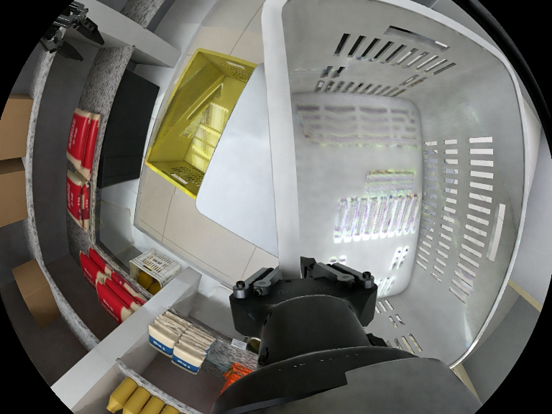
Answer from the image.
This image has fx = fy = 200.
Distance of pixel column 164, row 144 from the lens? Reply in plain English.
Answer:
Maybe 79.9 centimetres.
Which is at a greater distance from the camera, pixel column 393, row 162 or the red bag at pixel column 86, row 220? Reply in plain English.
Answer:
Farther: the red bag at pixel column 86, row 220
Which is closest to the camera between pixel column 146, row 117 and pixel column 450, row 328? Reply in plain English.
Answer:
Pixel column 450, row 328 is closer.
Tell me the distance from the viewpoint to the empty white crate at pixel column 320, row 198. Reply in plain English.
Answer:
41.7 centimetres or so.
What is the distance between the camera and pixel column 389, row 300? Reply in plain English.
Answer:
Somewhere near 45.1 centimetres.
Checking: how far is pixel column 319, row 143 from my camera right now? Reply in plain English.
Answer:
It's 39.4 centimetres away.
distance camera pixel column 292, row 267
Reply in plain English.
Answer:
Close to 13.9 centimetres.
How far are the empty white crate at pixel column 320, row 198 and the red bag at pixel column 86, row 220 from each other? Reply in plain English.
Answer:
Close to 159.4 centimetres.
